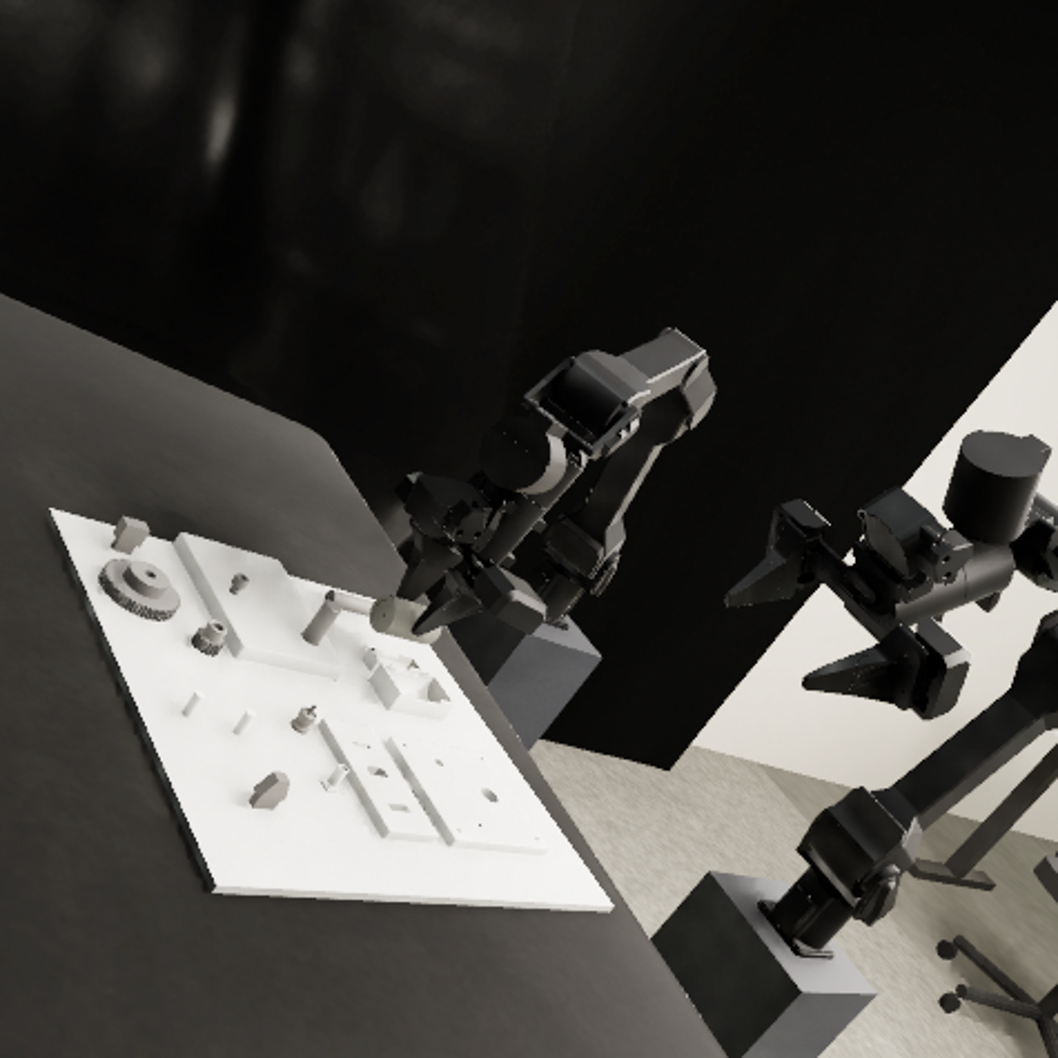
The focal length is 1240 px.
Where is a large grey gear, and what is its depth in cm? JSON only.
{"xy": [136, 589], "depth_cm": 91.2}
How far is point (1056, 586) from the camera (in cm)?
94.6
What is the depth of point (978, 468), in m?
0.845
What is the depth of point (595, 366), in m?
1.027
